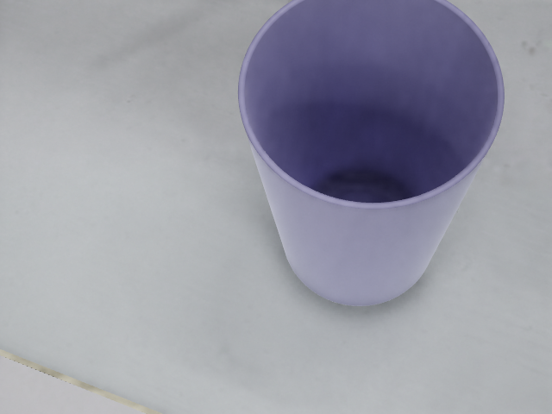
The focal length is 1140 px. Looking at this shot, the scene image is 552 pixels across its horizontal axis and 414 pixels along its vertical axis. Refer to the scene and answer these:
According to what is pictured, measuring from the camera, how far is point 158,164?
0.497 m

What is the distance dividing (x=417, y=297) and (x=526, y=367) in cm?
5.2

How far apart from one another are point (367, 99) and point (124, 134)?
0.121 m

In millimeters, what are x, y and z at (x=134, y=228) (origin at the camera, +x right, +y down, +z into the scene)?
(-60, 9, 485)

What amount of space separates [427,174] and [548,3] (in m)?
0.124

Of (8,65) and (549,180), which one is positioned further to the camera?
(8,65)

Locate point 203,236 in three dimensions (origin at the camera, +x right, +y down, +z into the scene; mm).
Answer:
(-31, 13, 482)

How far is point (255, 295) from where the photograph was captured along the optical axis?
18.50 inches

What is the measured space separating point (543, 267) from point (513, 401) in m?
0.059

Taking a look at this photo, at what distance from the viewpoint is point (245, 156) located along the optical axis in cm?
49.7

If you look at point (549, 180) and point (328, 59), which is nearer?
point (328, 59)

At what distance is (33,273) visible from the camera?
0.477 metres

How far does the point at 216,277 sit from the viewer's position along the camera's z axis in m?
0.474

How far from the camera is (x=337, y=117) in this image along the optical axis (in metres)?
0.449

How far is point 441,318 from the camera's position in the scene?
1.520ft

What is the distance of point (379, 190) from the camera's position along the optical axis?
1.590 ft

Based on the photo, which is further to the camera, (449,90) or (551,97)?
(551,97)

